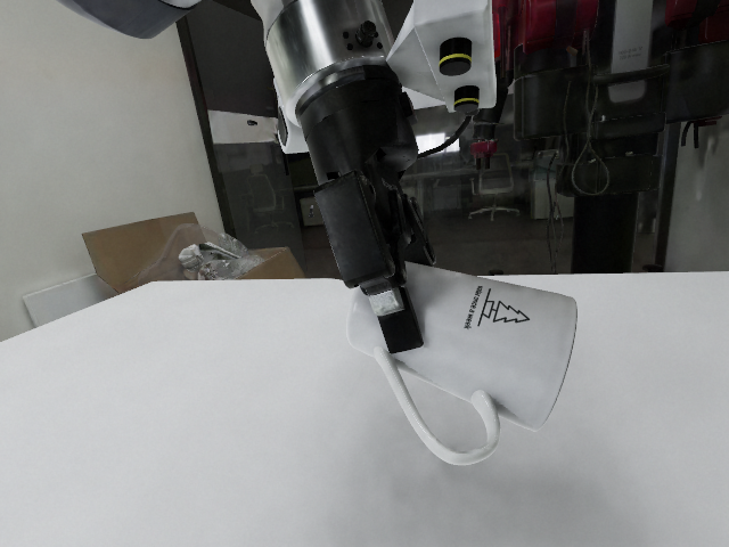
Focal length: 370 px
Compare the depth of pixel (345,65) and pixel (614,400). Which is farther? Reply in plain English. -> Of pixel (345,65) and pixel (614,400), the more remote from the camera is pixel (614,400).
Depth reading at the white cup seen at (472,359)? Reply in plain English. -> From the viewpoint of this photo, the white cup seen at (472,359) is 20.5 centimetres away.
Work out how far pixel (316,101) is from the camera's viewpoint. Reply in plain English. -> The image puts pixel (316,101) at a depth of 23.1 centimetres.
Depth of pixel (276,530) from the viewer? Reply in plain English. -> The camera sees pixel (276,530) at a depth of 23.4 centimetres.
